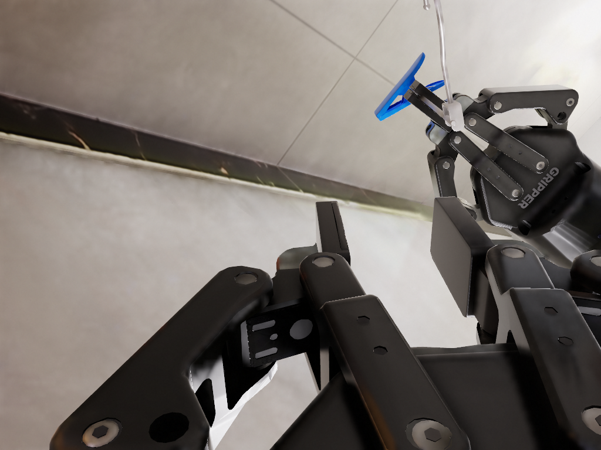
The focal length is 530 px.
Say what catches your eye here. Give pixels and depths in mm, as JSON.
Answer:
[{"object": "blue clip", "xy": [401, 104], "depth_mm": 407}]

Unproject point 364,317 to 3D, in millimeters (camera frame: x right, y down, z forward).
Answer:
(12, 17, 97)

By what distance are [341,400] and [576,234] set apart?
1.081 feet

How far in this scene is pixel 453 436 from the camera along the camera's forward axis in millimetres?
72

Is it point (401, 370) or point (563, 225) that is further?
point (563, 225)

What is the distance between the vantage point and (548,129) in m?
0.365

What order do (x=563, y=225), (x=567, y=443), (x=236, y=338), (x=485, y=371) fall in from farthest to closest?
(x=563, y=225) → (x=236, y=338) → (x=485, y=371) → (x=567, y=443)

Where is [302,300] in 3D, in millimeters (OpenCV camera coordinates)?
(0, 17, 120)

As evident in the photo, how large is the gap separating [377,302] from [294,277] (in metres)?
0.032

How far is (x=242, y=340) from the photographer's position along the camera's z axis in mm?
119

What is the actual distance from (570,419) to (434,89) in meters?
0.349

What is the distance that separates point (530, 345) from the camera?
3.51 inches

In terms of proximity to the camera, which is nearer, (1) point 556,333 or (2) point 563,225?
(1) point 556,333

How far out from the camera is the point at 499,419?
8.3cm

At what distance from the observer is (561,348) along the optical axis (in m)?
0.087

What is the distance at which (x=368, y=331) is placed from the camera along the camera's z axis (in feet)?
0.306

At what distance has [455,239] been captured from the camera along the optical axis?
14.7cm

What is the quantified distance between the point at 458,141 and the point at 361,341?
299 millimetres
